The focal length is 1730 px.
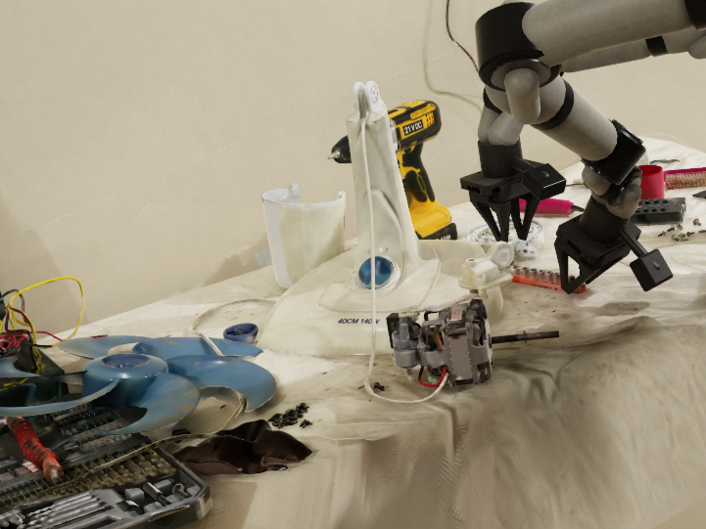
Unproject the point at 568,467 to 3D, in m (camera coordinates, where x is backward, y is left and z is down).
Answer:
(-2.007, -0.249, 0.236)

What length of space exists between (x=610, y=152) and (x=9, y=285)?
0.914 meters

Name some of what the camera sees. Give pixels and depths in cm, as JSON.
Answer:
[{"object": "red ribbed rod", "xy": [29, 435], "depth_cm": 199.2}, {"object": "tangled wires", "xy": [24, 318], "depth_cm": 223.8}, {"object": "pink scrub brush", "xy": [684, 180], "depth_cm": 264.0}, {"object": "dark brown rag", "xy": [258, 450], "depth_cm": 191.3}, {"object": "grey fan motor", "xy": [436, 349], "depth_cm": 203.3}, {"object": "blue fan blade", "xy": [106, 379], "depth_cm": 207.9}]

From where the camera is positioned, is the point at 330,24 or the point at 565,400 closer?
the point at 565,400

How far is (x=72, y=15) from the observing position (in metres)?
2.418

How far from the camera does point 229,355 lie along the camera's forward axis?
2245 mm

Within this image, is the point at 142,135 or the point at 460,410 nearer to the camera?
the point at 460,410

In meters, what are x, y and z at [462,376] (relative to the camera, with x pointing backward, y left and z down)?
(-2.012, -0.127, 0.131)

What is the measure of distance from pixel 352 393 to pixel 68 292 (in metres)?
0.616

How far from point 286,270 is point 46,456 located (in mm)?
599

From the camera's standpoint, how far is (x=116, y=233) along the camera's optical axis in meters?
2.518

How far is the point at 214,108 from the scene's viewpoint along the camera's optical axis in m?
2.545

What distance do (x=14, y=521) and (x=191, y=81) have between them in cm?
89.9

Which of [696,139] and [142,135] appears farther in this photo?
[696,139]

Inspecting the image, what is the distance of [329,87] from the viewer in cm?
262.3

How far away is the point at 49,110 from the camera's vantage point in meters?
2.433

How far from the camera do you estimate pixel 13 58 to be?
7.852 feet

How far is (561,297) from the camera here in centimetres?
225.7
